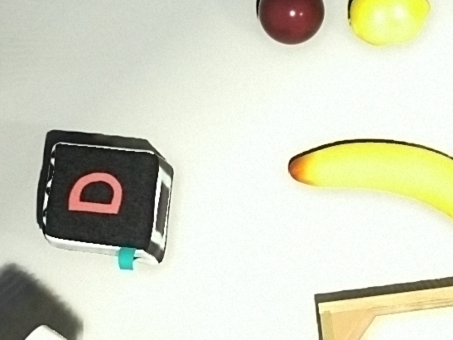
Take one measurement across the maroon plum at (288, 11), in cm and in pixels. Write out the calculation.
True size ~ 5.0 cm
Edges: (258, 11), (324, 11)
Apparent size = 324 - 258 = 66 px
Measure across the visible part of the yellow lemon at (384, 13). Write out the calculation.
True size ~ 6.1 cm
Edges: (351, 22), (429, 3)
Apparent size = sqrt((429 - 351)**2 + (22 - 3)**2) = 80 px
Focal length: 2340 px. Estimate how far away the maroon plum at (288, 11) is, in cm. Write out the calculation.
Distance from the camera = focal length * true size / apparent size = 2340 * 5.0 / 66 = 177.3 cm
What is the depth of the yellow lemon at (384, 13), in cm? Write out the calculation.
Distance from the camera = focal length * true size / apparent size = 2340 * 6.1 / 80 = 178.4 cm
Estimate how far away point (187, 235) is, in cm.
179.5
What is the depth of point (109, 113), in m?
1.831
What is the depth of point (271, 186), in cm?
178.9
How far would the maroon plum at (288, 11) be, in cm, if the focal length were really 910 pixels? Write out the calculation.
Distance from the camera = focal length * true size / apparent size = 910 * 5.0 / 66 = 68.9 cm
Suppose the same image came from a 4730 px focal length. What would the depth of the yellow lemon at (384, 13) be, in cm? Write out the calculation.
Distance from the camera = focal length * true size / apparent size = 4730 * 6.1 / 80 = 360.7 cm
